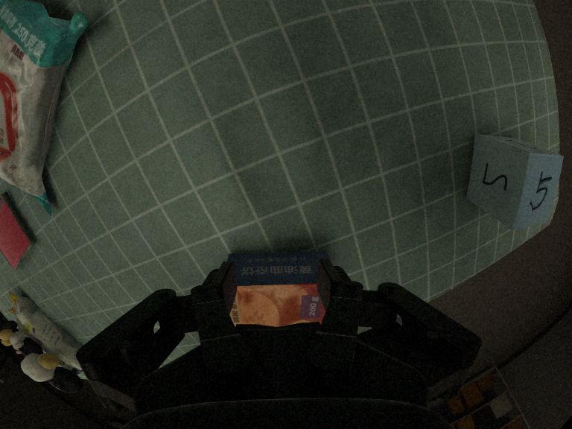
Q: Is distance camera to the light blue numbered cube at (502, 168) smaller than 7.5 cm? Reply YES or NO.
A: NO
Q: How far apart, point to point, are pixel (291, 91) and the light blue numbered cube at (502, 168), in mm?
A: approx. 189 mm
